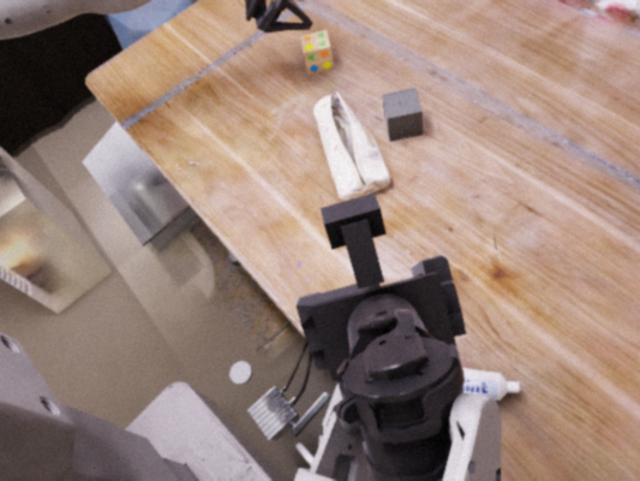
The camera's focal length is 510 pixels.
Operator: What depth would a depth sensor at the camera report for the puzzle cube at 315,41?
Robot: 911 mm.
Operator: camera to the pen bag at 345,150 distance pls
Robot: 776 mm.
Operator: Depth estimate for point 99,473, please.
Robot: 737 mm.
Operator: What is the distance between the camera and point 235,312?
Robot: 1706 mm.
